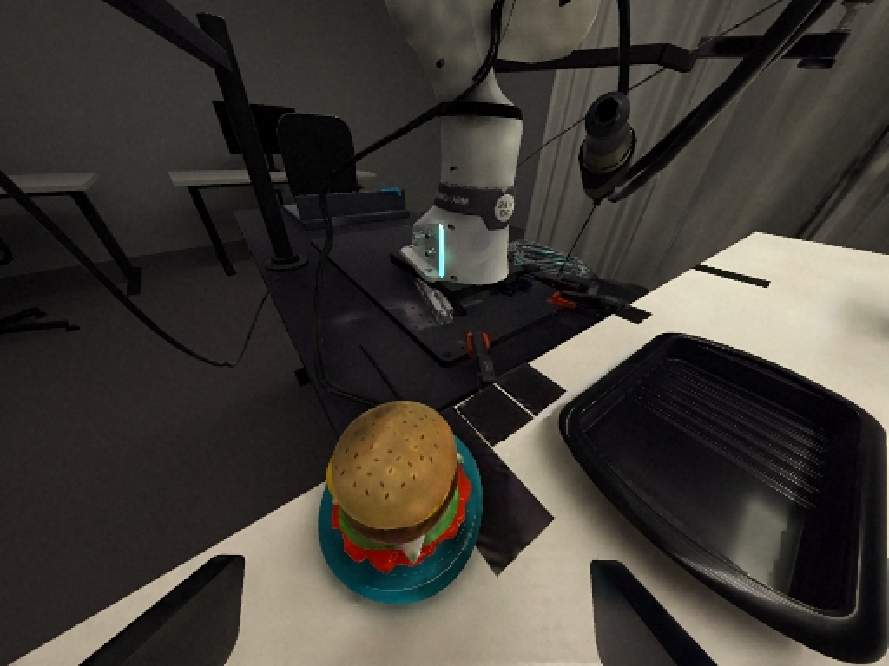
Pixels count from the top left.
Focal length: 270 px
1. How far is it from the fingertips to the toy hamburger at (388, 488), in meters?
0.045 m
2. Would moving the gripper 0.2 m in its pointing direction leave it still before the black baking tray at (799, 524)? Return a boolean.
False
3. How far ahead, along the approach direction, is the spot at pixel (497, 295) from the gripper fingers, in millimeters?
392 mm
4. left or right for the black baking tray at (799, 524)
Right
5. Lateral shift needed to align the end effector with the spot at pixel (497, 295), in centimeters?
Right: 10.3 cm
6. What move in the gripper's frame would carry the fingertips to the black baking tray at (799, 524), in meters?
Right: 0.232 m, down: 0.041 m, forward: 0.101 m
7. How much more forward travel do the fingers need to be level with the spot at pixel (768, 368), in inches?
6.9 in
